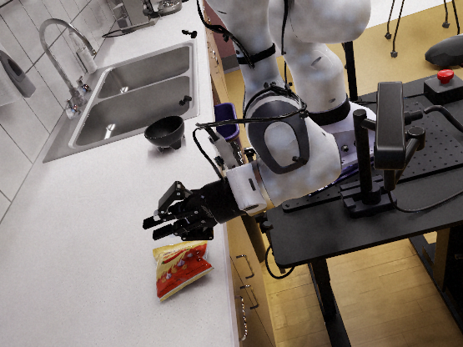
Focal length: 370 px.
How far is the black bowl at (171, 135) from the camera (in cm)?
105.3
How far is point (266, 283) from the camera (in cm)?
173.1
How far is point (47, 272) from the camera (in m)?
0.831
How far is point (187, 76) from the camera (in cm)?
151.5
